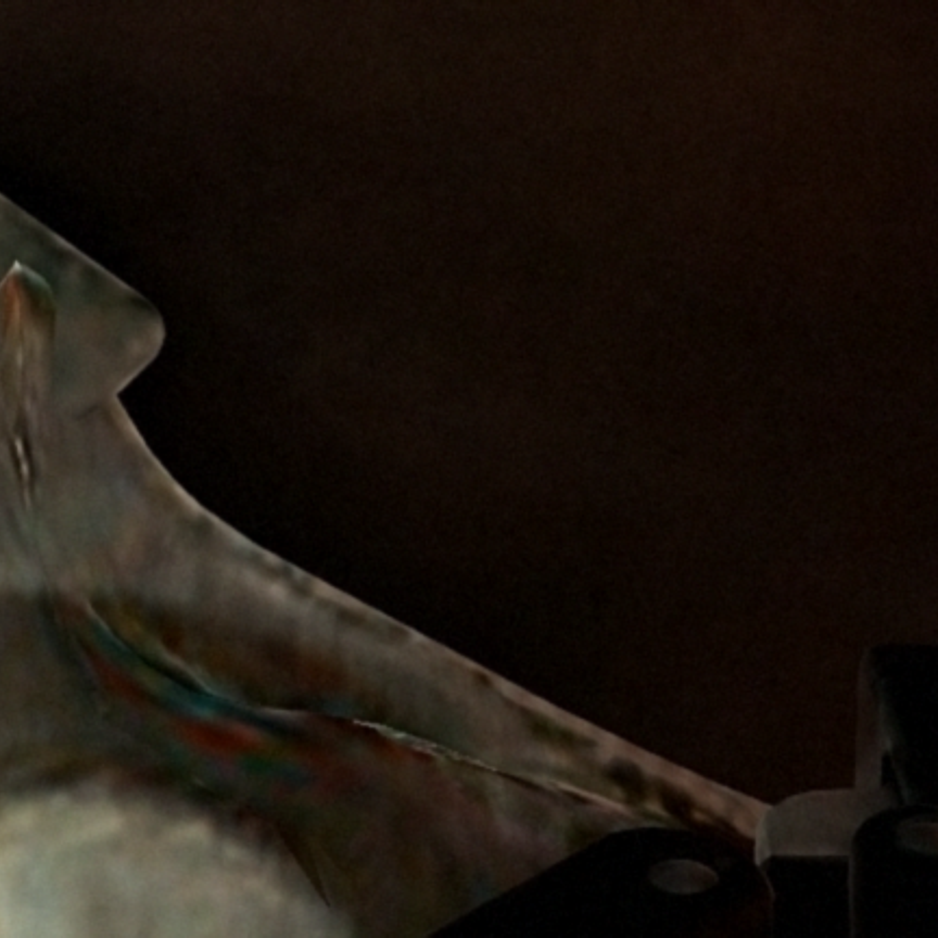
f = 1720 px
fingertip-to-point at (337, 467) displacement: 6.4 centimeters left; 1.1 centimeters up; 5.4 centimeters forward.
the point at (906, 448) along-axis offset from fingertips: 9.0 centimeters.
